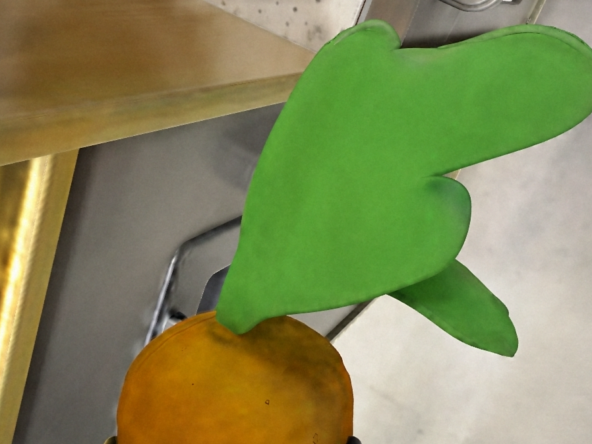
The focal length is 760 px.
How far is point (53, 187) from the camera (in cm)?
19.7
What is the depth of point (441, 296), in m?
0.110
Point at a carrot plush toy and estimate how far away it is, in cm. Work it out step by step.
Position in the image: (236, 421)
Opposite edges: (244, 203), (499, 354)
Size in the image = √((499 - 244)² + (354 - 203)²) = 296 px
Actual size ≈ 4.7 cm
Depth = focal length · actual size / size in the image = 760 · 4.7 / 296 = 12.1 cm
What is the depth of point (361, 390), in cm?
104.4
